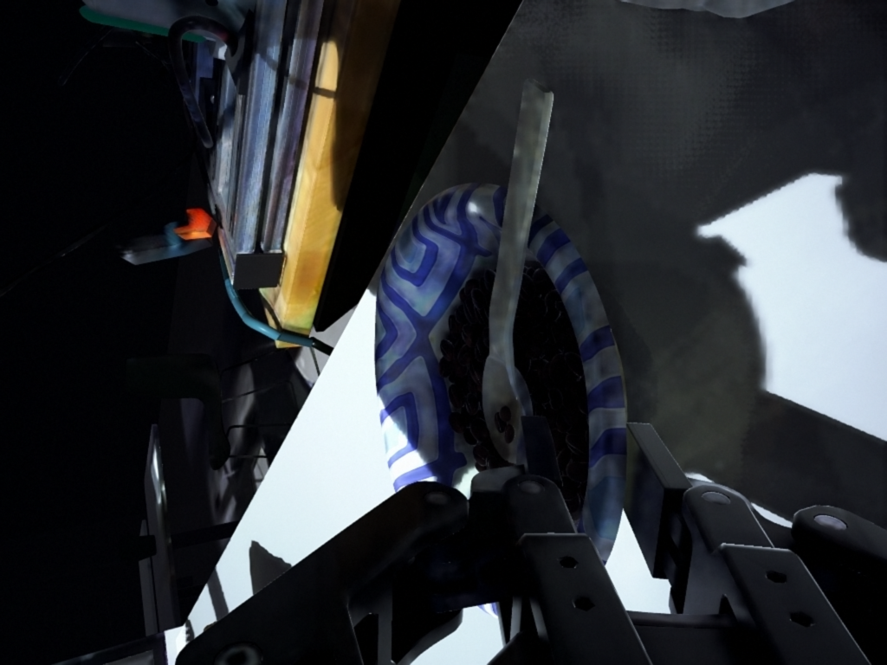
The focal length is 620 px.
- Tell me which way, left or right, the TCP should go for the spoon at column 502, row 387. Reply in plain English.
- Confirmed: left.
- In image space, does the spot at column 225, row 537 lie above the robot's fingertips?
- No.
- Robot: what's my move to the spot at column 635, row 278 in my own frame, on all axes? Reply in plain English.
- About 2.1 cm right, 4.2 cm up and 4.0 cm forward.
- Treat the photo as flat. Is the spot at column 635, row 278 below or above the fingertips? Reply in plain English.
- In the photo, the spot at column 635, row 278 is above the fingertips.
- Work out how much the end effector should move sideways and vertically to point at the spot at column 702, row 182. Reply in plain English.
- Just 3.4 cm right and 7.1 cm up.
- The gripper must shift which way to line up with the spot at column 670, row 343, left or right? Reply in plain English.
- Right.
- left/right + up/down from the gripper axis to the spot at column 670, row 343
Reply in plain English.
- Aligning the claw with the spot at column 670, row 343 in the gripper's frame takes 2.9 cm right and 2.5 cm up.
